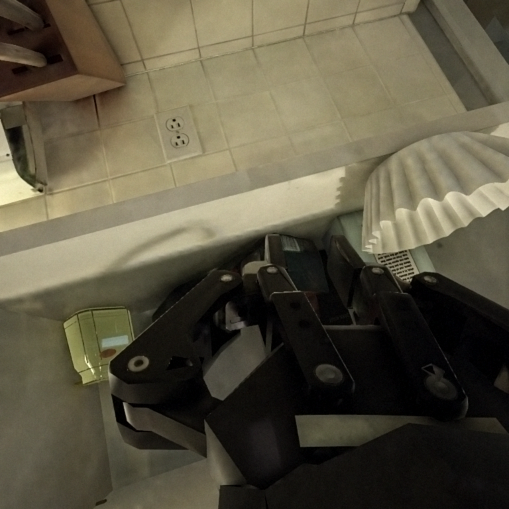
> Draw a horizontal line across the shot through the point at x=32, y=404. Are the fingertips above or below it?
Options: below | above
above
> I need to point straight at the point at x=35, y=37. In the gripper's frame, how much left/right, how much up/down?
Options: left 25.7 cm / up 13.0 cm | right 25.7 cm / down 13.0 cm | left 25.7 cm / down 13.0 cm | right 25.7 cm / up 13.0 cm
left 25.7 cm / up 13.0 cm
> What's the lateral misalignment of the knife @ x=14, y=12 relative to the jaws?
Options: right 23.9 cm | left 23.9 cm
left 23.9 cm
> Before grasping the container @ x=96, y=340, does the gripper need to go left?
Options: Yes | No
Yes
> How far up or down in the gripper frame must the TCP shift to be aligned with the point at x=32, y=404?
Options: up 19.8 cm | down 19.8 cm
down 19.8 cm
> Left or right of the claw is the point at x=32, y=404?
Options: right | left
left
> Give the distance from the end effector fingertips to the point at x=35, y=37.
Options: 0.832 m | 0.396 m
0.396 m
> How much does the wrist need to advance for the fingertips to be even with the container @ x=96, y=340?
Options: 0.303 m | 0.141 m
0.141 m
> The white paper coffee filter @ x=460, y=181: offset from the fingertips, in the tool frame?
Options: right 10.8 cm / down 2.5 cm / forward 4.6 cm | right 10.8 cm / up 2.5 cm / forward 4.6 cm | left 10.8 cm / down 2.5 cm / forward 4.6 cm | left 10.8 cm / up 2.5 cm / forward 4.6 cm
right 10.8 cm / up 2.5 cm / forward 4.6 cm
